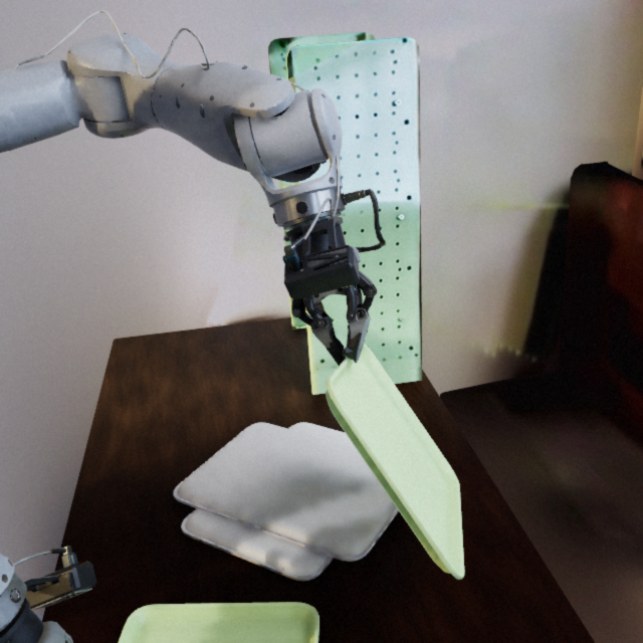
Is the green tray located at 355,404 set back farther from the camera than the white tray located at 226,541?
No.

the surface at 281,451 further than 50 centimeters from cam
Yes.

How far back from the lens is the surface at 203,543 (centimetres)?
Roughly 94.7 centimeters.

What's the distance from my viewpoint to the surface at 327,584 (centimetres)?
86.6 centimeters, roughly.

